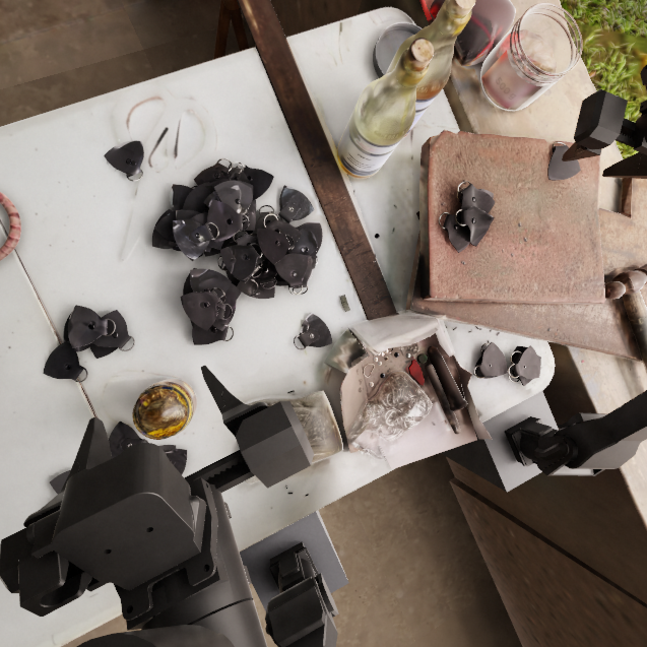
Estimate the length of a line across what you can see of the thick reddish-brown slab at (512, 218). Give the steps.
True size ≈ 26.7 cm
Opposite edges: (510, 301), (515, 137)
Size in pixels = √((515 − 510)² + (301 − 137)²) = 164 px
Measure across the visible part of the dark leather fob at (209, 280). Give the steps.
True size ≈ 5.9 cm
Opposite edges: (190, 279), (231, 282)
Size in pixels = √((231 − 190)² + (282 − 279)²) = 41 px
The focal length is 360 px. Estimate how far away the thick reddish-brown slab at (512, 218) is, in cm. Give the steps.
Depth = focal length × true size / size in pixels = 360 × 26.7 / 164 = 58.6 cm
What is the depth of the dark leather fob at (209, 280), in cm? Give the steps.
Depth = focal length × true size / size in pixels = 360 × 5.9 / 41 = 51.8 cm
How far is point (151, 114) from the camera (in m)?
0.560
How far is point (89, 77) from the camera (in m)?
1.241
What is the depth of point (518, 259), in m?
0.583
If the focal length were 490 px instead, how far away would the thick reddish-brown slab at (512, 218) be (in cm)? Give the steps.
Depth = focal length × true size / size in pixels = 490 × 26.7 / 164 = 79.8 cm
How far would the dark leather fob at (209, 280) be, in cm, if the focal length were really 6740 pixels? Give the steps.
Depth = focal length × true size / size in pixels = 6740 × 5.9 / 41 = 969.9 cm
